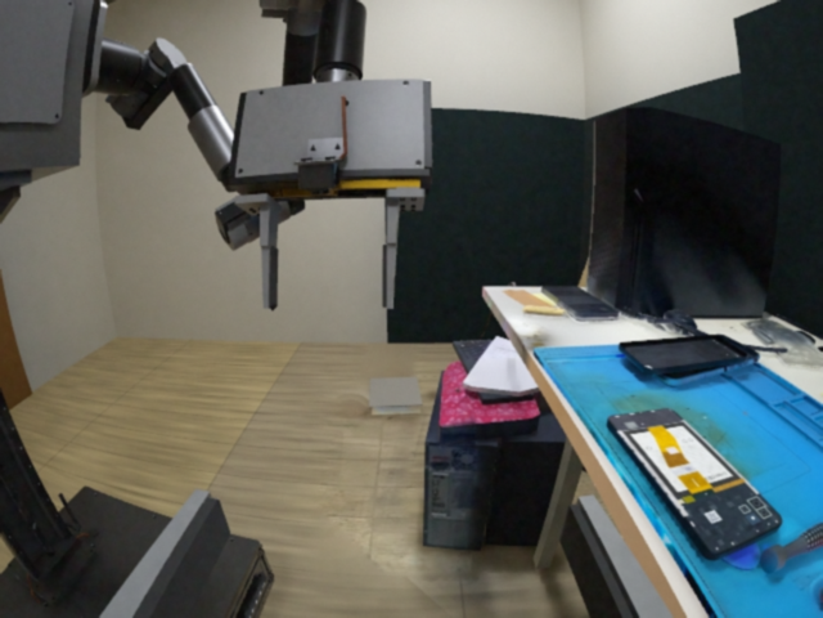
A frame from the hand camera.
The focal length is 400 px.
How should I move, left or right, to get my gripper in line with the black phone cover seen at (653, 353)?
Right
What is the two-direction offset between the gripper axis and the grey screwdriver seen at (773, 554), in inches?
8.2 in right and 3.7 in down
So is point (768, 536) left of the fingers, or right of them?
Right
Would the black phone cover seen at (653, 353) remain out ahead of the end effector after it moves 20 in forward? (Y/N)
N
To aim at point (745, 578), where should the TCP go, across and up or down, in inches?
7.5 in right and 4.3 in down
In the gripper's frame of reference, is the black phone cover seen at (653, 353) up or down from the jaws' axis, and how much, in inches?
3.1 in down
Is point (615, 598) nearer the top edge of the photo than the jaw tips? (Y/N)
N
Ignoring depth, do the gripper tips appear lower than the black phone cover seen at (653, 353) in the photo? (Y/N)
Y
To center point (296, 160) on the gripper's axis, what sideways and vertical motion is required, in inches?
3.1 in left and 4.3 in up
